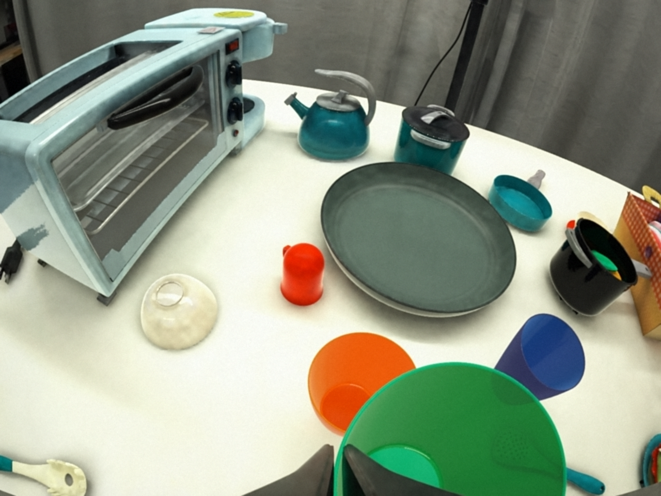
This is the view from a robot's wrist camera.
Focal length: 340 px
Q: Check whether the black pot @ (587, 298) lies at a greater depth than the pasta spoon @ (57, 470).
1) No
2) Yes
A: 2
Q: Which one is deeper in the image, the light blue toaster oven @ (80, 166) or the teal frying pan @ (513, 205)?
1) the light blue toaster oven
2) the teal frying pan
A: 2
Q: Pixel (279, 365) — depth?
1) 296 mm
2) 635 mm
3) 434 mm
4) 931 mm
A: 1
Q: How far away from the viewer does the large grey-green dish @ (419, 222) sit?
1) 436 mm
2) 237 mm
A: 1
